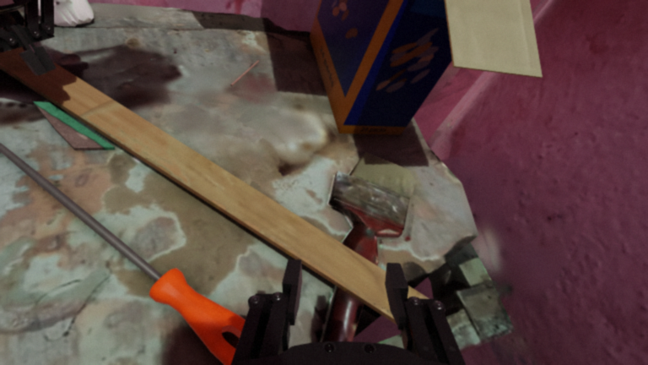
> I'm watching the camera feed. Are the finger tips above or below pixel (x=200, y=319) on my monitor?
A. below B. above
B.
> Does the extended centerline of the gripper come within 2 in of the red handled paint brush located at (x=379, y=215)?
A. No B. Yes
A.
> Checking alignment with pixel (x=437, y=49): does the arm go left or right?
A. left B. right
B.
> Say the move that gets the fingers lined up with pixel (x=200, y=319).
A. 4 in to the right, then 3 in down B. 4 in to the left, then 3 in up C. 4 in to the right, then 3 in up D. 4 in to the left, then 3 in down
D.
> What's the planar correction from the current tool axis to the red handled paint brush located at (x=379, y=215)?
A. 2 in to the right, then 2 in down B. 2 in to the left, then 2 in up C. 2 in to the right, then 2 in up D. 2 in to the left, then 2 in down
A.
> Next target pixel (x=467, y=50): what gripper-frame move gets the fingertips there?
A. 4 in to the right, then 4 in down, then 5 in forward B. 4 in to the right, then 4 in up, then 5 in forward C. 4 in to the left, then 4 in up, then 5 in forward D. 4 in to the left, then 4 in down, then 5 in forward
B.
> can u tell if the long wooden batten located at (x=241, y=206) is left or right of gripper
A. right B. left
B.
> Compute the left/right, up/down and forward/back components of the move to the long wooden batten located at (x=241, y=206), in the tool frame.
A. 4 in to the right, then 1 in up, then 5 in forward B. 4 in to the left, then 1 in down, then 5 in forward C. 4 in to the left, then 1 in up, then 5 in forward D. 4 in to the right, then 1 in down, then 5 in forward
B.
